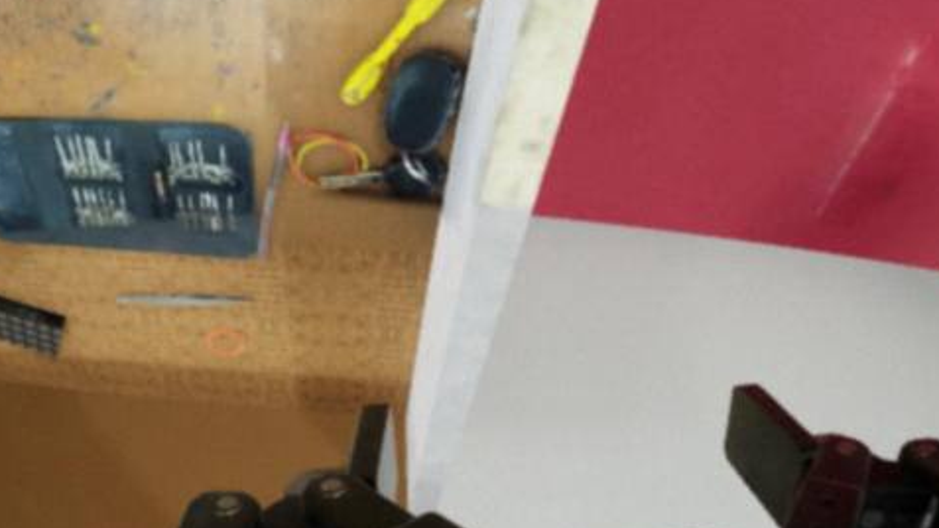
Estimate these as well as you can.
The true width of the black oval case @ (x=439, y=85) is 4 centimeters.
The vector from the screwdriver bit case @ (x=2, y=186) to the thin pinkish rod @ (x=274, y=176) has a length of 20 centimeters.
